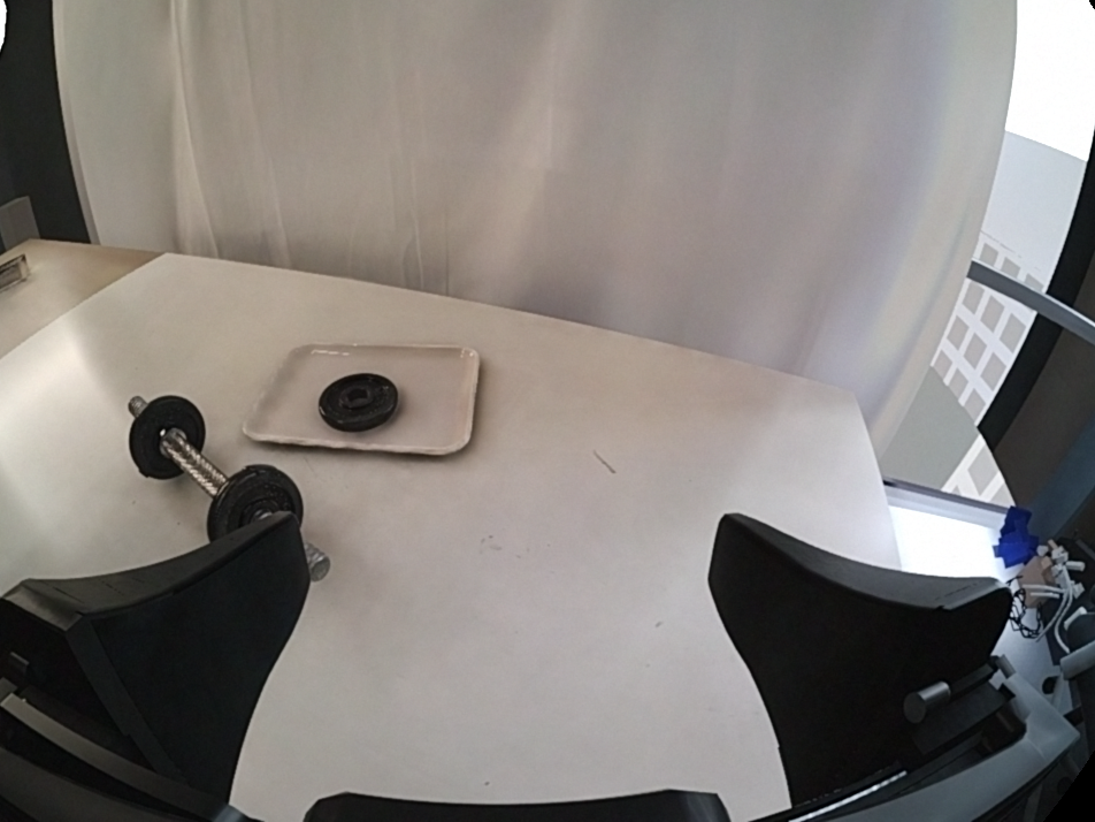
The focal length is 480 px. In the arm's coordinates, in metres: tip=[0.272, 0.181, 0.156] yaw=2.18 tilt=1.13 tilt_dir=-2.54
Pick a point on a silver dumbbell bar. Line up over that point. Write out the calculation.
Silver dumbbell bar: at (188, 459)
Going straight down, the gripper lands at: (498, 744)
Gap right in the image ≈ -0.295 m
Gap up in the image ≈ 0.196 m
Image right, in the arm's axes = (cos(yaw), sin(yaw)) = (cos(2.18), sin(2.18)) = (-0.572, 0.820)
Image up, in the arm's axes = (-sin(yaw), cos(yaw)) = (-0.820, -0.572)
Move = gap right × image right + gap up × image up = -0.295 × (-0.572, 0.820) + 0.196 × (-0.820, -0.572) = (0.008, -0.354) m
Goal = tip + move = (0.272, 0.181) + (0.008, -0.354) = (0.280, -0.173) m
Distance to move = √(0.008² + (-0.354)²) = 0.354 m
Lined up before moving (within 0.02 m)? 0.354 ≥ 0.02, so no
